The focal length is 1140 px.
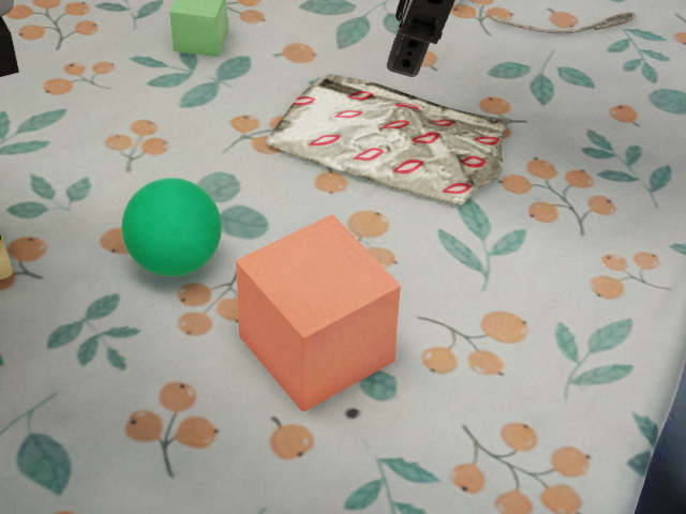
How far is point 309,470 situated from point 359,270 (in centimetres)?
11.6

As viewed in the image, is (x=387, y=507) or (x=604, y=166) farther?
(x=604, y=166)

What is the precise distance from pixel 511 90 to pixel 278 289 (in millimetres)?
333

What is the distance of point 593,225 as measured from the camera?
30.78 inches

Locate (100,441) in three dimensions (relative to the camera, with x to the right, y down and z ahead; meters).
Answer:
(-0.137, 0.104, 0.643)

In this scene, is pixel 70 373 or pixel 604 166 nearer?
pixel 70 373

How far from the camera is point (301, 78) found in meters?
0.89

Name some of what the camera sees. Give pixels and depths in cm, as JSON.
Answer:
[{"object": "orange cube block", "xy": [288, 293], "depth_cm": 63.6}, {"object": "green ball", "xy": [191, 228], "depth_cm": 69.5}, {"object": "silver foil packet", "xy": [317, 119], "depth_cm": 84.4}]

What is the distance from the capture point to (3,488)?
619 millimetres

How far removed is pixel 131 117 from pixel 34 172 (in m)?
0.09

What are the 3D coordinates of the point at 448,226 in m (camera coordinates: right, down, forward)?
(0.072, -0.021, 0.776)

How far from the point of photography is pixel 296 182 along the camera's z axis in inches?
31.55

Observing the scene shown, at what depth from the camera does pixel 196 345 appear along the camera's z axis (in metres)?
0.69

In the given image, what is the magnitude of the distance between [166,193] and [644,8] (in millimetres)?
489

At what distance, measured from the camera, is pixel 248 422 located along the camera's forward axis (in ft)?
2.15

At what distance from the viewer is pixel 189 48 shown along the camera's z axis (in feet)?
2.95

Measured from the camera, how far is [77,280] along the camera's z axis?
28.70 inches

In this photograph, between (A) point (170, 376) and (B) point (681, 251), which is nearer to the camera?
(A) point (170, 376)
